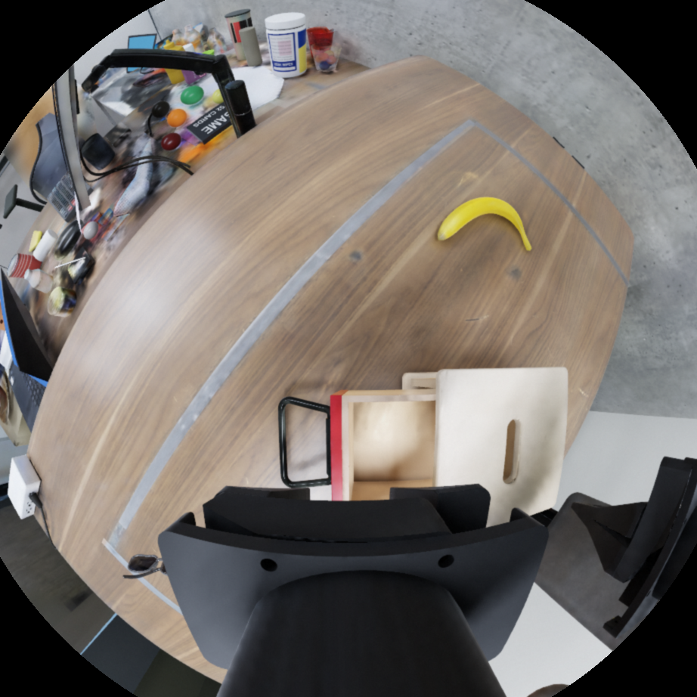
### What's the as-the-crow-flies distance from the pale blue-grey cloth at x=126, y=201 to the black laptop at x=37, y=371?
16.6 in

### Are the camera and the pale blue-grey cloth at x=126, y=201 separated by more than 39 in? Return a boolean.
false

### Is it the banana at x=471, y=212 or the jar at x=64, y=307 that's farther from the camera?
the jar

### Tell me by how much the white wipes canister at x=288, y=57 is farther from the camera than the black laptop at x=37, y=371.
5.9 in

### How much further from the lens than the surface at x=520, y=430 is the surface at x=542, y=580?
1.3 in

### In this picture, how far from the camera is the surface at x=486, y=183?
14.0 in

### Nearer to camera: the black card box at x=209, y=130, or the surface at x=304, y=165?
the surface at x=304, y=165

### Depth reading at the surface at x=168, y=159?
14.9 in

